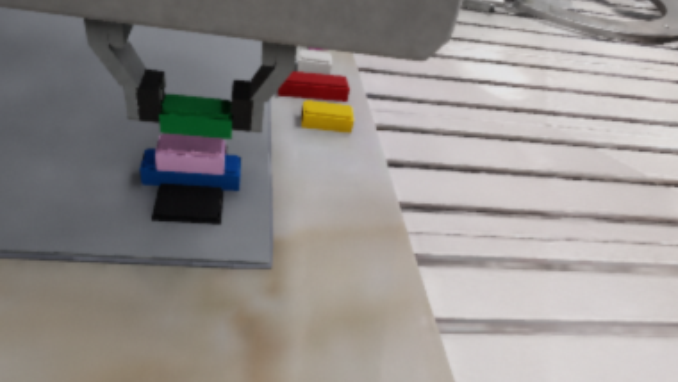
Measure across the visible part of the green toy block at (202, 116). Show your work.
Physical span ~ 3.1 cm
Opposite edges: (160, 113), (231, 119)
Span in the image = sqrt((231 - 160)**2 + (119 - 113)**2) = 71 px
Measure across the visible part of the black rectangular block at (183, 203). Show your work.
Physical span ~ 3.2 cm
Opposite edges: (155, 201), (222, 206)
Span in the image = sqrt((222 - 155)**2 + (206 - 201)**2) = 67 px
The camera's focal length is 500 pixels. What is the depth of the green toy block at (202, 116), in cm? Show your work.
Distance from the camera = focal length * physical span / span in the image = 500 * 3.1 / 71 = 21.8 cm
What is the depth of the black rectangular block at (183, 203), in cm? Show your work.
Distance from the camera = focal length * physical span / span in the image = 500 * 3.2 / 67 = 23.9 cm
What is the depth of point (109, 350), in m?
0.187
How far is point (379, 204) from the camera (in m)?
0.270
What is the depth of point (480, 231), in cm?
26.8
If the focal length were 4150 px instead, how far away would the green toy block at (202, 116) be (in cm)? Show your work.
Distance from the camera = focal length * physical span / span in the image = 4150 * 3.1 / 71 = 181.2 cm
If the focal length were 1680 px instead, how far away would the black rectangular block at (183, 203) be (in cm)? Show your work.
Distance from the camera = focal length * physical span / span in the image = 1680 * 3.2 / 67 = 80.2 cm
